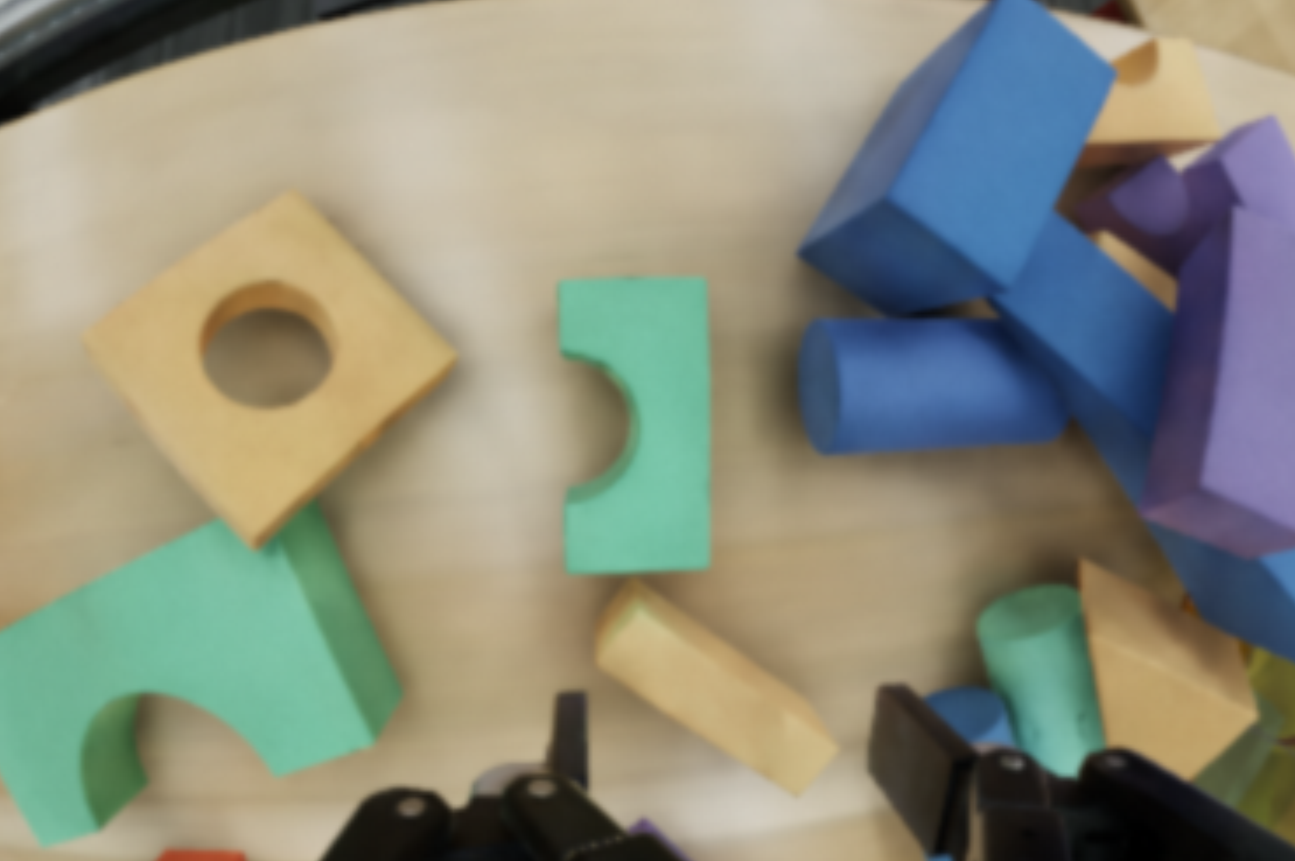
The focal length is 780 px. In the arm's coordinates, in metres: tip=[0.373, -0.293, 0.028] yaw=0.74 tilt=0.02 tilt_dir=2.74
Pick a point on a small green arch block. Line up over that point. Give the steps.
Small green arch block: pixel (656, 498)
Where the gripper would land: (702, 655)
Offset right in the image ≈ -0.013 m
Offset up in the image ≈ 0.042 m
Image right, in the arm's axes = (cos(yaw), sin(yaw)) = (cos(0.74), sin(0.74)) = (0.738, 0.674)
Image up, in the arm's axes = (-sin(yaw), cos(yaw)) = (-0.674, 0.738)
Move = offset right × image right + offset up × image up = -0.013 × (0.738, 0.674) + 0.042 × (-0.674, 0.738) = (-0.038, 0.022) m
Target = tip + move = (0.373, -0.293) + (-0.038, 0.022) = (0.335, -0.271) m
Distance to move = √((-0.038)² + 0.022²) = 0.044 m
Lined up to begin with (within 0.02 m)? 0.044 ≥ 0.02, so no
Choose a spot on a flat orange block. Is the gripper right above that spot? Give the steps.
Flat orange block: pixel (803, 747)
Where the gripper would land: (702, 655)
Offset right in the image ≈ 0.030 m
Offset up in the image ≈ -0.028 m
Image right, in the arm's axes = (cos(yaw), sin(yaw)) = (cos(0.74), sin(0.74)) = (0.738, 0.674)
Image up, in the arm's axes = (-sin(yaw), cos(yaw)) = (-0.674, 0.738)
Move = offset right × image right + offset up × image up = 0.030 × (0.738, 0.674) + (-0.028) × (-0.674, 0.738) = (0.041, 0.000) m
Target = tip + move = (0.373, -0.293) + (0.041, 0.000) = (0.414, -0.293) m
Distance to move = √(0.041² + 0.000²) = 0.041 m
Lined up (within 0.02 m)? 0.041 ≥ 0.02, so no
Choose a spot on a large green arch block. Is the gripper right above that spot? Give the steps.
Large green arch block: pixel (253, 666)
Where the gripper would land: (702, 655)
Offset right in the image ≈ -0.124 m
Offset up in the image ≈ -0.007 m
Image right, in the arm's axes = (cos(yaw), sin(yaw)) = (cos(0.74), sin(0.74)) = (0.738, 0.674)
Image up, in the arm's axes = (-sin(yaw), cos(yaw)) = (-0.674, 0.738)
Move = offset right × image right + offset up × image up = -0.124 × (0.738, 0.674) + (-0.007) × (-0.674, 0.738) = (-0.087, -0.089) m
Target = tip + move = (0.373, -0.293) + (-0.087, -0.089) = (0.286, -0.382) m
Distance to move = √((-0.087)² + (-0.089)²) = 0.124 m
Lined up (within 0.02 m)? 0.124 ≥ 0.02, so no
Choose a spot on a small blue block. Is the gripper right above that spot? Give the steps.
Small blue block: pixel (873, 376)
Where the gripper would land: (702, 655)
Offset right in the image ≈ 0.042 m
Offset up in the image ≈ 0.076 m
Image right, in the arm's axes = (cos(yaw), sin(yaw)) = (cos(0.74), sin(0.74)) = (0.738, 0.674)
Image up, in the arm's axes = (-sin(yaw), cos(yaw)) = (-0.674, 0.738)
Move = offset right × image right + offset up × image up = 0.042 × (0.738, 0.674) + 0.076 × (-0.674, 0.738) = (-0.020, 0.084) m
Target = tip + move = (0.373, -0.293) + (-0.020, 0.084) = (0.353, -0.209) m
Distance to move = √((-0.020)² + 0.084²) = 0.086 m
Lined up (within 0.02 m)? 0.086 ≥ 0.02, so no
